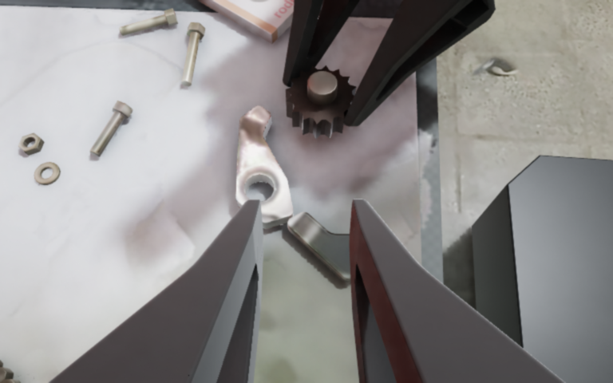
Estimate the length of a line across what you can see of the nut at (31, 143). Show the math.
Physical size ≈ 1.1 cm
Opposite edges: (22, 136), (40, 151)
Apparent size = √((40 − 22)² + (151 − 136)²) = 23 px
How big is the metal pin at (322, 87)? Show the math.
Physical size ≈ 1.4 cm
Opposite edges: (322, 71), (322, 105)
Apparent size = 105 − 71 = 34 px
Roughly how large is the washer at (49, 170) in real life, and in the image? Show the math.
Physical size ≈ 1.2 cm
Opposite edges: (38, 182), (56, 164)
Apparent size = √((56 − 38)² + (182 − 164)²) = 25 px
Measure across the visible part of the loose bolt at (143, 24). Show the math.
Physical size ≈ 3.2 cm
Opposite edges: (119, 31), (176, 15)
Apparent size = √((176 − 119)² + (31 − 15)²) = 59 px
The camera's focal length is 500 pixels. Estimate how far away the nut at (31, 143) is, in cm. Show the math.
Distance = focal length × physical size ÷ apparent size = 500 × 1.1 ÷ 23 = 23.9 cm
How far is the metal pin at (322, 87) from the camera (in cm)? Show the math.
Distance = focal length × physical size ÷ apparent size = 500 × 1.4 ÷ 34 = 20.6 cm
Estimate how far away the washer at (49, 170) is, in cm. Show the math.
Distance = focal length × physical size ÷ apparent size = 500 × 1.2 ÷ 25 = 24.0 cm
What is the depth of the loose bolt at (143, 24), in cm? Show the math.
Distance = focal length × physical size ÷ apparent size = 500 × 3.2 ÷ 59 = 27.1 cm
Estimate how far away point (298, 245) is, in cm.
22.8
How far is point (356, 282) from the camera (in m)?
0.106
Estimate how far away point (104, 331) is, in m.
0.213
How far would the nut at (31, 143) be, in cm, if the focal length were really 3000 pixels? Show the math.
Distance = focal length × physical size ÷ apparent size = 3000 × 1.1 ÷ 23 = 143.5 cm
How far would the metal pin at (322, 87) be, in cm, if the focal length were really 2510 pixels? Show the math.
Distance = focal length × physical size ÷ apparent size = 2510 × 1.4 ÷ 34 = 103.4 cm
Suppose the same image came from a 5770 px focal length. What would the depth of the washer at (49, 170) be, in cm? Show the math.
Distance = focal length × physical size ÷ apparent size = 5770 × 1.2 ÷ 25 = 277.0 cm
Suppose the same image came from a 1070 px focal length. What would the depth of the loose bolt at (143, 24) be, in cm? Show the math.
Distance = focal length × physical size ÷ apparent size = 1070 × 3.2 ÷ 59 = 58.0 cm
